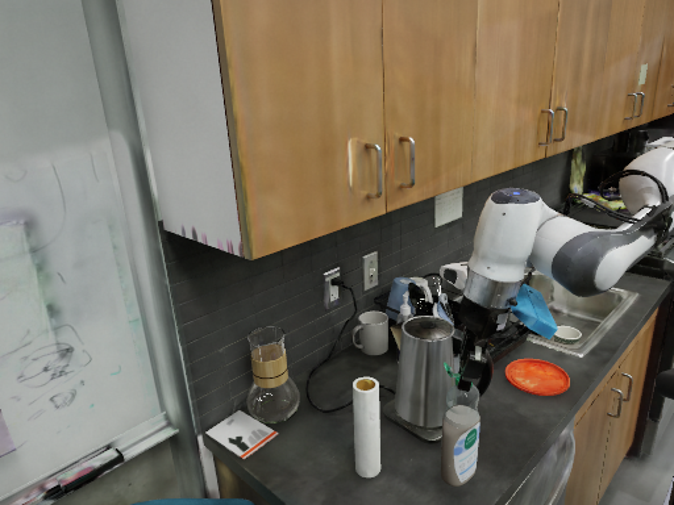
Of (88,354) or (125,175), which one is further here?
(88,354)

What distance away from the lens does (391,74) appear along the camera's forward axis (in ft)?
3.077

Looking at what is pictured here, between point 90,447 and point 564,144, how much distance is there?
163.9cm

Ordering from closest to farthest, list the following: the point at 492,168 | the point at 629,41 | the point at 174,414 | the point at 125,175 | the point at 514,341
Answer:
the point at 125,175
the point at 174,414
the point at 492,168
the point at 514,341
the point at 629,41

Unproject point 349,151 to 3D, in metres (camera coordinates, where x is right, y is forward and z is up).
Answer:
(0.023, 0.896, 0.186)

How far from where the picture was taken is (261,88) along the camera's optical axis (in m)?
0.732

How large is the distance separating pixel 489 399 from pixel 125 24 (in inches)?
44.75

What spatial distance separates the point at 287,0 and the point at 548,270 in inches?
22.44

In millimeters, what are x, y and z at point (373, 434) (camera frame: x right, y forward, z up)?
(72, 968, -363)

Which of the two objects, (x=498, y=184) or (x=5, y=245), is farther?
(x=498, y=184)

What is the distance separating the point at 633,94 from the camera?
78.56 inches

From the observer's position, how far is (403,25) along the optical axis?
0.934 meters

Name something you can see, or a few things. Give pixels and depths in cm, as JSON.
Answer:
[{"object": "curved silver bar", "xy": [546, 472], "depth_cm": 112.4}, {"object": "glass coffee maker", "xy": [271, 380], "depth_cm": 114.6}, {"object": "white booklet", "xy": [240, 433], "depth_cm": 114.1}, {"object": "yellow-green slab", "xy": [575, 176], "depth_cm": 246.5}, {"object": "cabinet door", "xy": [498, 103], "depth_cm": 126.0}, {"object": "whiteboard eraser", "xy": [102, 466], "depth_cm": 109.3}]

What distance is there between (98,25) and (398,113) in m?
0.593

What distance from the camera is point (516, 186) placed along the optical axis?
83.18 inches

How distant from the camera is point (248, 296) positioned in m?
1.172

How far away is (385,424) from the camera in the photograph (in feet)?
3.777

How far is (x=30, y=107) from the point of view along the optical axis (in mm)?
910
